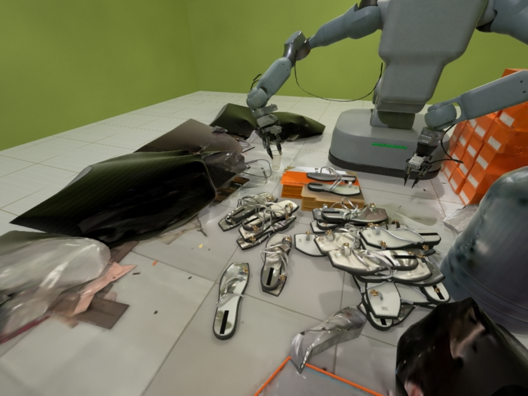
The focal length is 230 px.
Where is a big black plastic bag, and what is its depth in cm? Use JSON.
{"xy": [106, 198], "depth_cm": 93.7}
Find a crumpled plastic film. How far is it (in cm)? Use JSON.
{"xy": [342, 321], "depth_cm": 61.6}
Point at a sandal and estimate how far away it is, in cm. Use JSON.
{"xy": [394, 240], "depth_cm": 73.2}
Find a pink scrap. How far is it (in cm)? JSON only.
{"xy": [93, 286], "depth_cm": 72.3}
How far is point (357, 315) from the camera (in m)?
0.640
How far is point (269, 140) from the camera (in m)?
1.133
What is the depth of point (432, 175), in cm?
115.4
